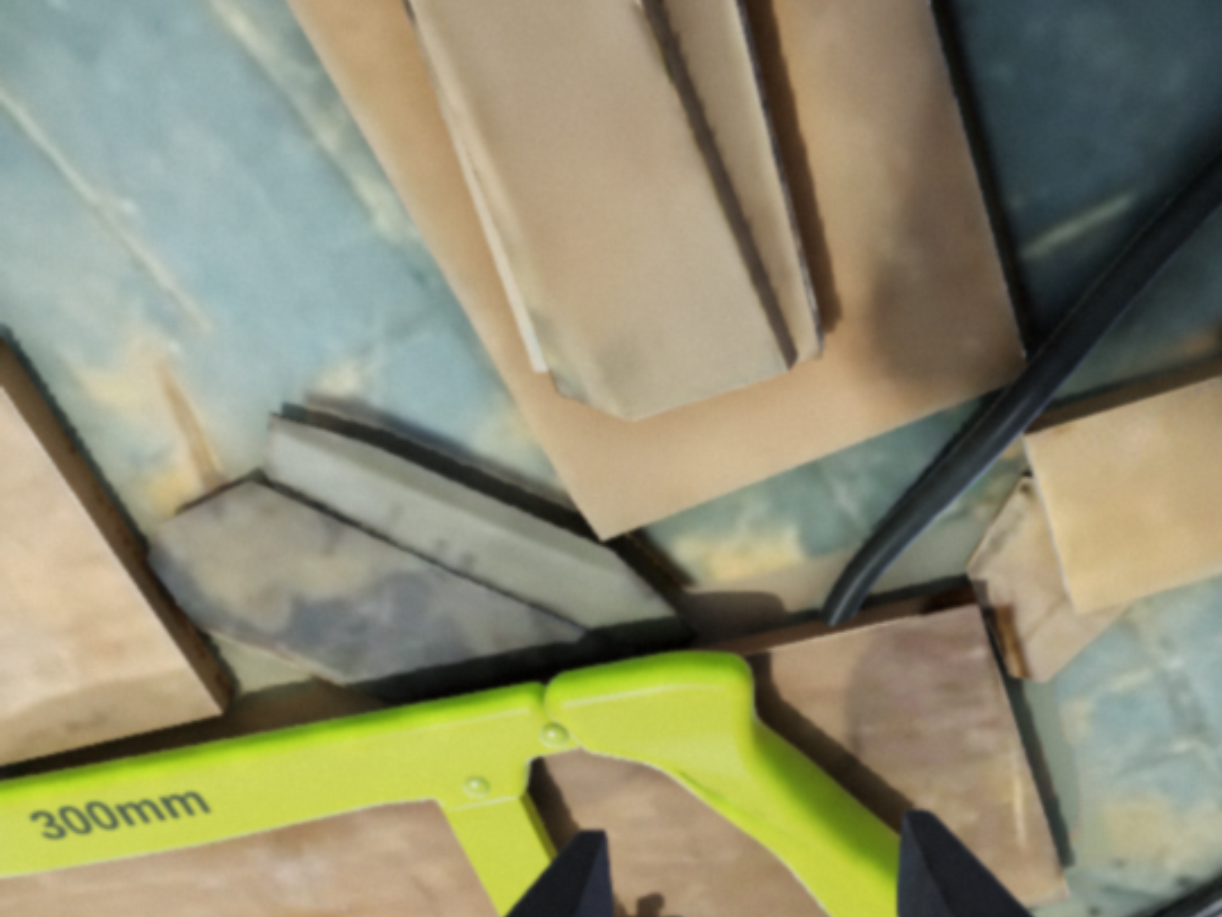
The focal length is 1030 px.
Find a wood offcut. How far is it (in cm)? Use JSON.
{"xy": [601, 116], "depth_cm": 15.4}
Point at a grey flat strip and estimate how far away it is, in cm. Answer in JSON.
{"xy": [604, 601], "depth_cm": 22.9}
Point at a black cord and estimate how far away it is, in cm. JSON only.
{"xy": [1080, 326], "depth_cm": 18.3}
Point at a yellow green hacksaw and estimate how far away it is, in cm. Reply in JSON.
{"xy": [195, 805], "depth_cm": 24.2}
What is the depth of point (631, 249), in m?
0.165
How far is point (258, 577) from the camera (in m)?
0.228
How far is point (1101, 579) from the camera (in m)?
0.217
